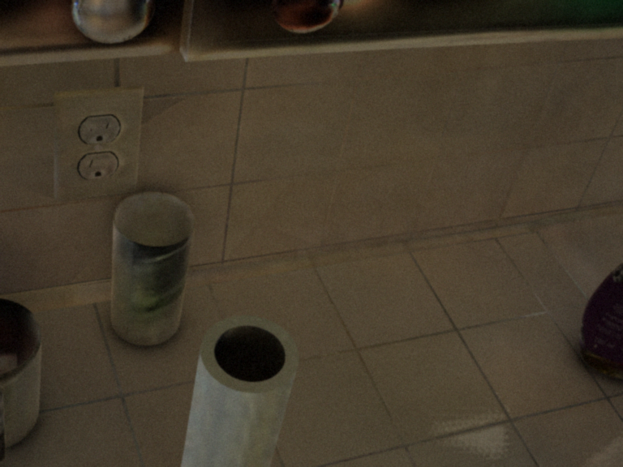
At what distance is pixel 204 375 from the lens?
22.02 inches

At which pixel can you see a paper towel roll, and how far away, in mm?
[246, 363], 608 mm

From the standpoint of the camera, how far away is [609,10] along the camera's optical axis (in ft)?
1.56

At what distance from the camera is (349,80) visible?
870 mm

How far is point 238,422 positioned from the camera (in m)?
0.57

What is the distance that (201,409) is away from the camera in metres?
0.58

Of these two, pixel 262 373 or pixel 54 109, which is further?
pixel 54 109

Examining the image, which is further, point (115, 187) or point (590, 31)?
point (115, 187)

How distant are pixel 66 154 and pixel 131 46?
427mm

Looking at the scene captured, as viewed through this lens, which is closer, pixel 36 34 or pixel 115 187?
pixel 36 34

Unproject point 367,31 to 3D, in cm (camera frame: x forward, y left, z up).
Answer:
(43.2, -2.5, 9.0)

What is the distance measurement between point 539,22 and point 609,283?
20.17 inches

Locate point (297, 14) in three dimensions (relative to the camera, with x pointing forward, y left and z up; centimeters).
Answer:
(37.9, 0.6, 8.5)

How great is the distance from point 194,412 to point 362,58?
39.2 centimetres

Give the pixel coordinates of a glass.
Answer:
(143, 293)

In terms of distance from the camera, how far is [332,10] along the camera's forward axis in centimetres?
38.4

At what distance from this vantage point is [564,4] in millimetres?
462

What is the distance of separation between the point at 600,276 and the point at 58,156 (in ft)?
2.00

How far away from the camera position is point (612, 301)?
924 mm
